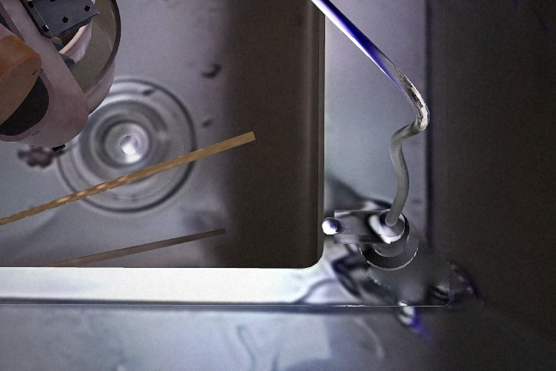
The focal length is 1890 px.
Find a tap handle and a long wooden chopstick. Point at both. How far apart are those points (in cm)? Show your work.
Tap handle: at (363, 230), depth ≈ 121.6 cm
Long wooden chopstick: at (140, 173), depth ≈ 148.2 cm
Offset across the image ≈ 17.4 cm
Depth offset = 148.2 - 121.6 = 26.6 cm
Straight-line distance = √(offset across the image² + depth offset²) = √(17.4² + 26.6²) = 31.8 cm
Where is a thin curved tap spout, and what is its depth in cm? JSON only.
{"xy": [419, 124], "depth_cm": 106.6}
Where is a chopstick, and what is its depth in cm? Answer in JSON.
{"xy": [59, 264], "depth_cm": 146.1}
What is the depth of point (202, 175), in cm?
149.1
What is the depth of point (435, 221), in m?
1.263
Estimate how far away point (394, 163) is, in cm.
111.0
